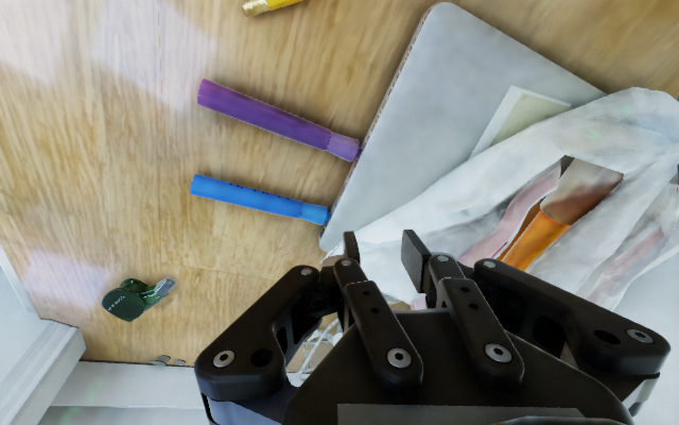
1. Is the blue marker near (255, 201) or is the purple marker near (256, 115) the farther one from the camera? Answer in a sentence.
My answer is the blue marker.
2. How far away does the silver laptop near (428, 109) sit from the point where this was shot? (in cm) Answer in a sentence.
The silver laptop near (428, 109) sits about 19.1 cm away.
3. How far is the spot at pixel (645, 99) from where the picture was taken? (in cm) Answer in a sentence.
Its depth is about 19.2 cm.
4. Range to the green correction tape near (122, 303)? (in cm) Tell me briefly.
Somewhere near 29.4 cm.
5. What's nearer the camera in this picture, the spot at pixel (639, 79) or the spot at pixel (594, 357)? Tell me briefly.
The spot at pixel (594, 357), I think.
6. For this image, is the spot at pixel (119, 256) less than 50 cm away from the camera? (Y/N)
Y.
7. Tell me which of the spot at pixel (97, 130) and the spot at pixel (133, 256) is more distant from the lens. Answer in a sentence.
The spot at pixel (133, 256) is further away.
8. please estimate depth for the spot at pixel (211, 37)
(in cm) Tell me briefly.
Maybe 16.9 cm.
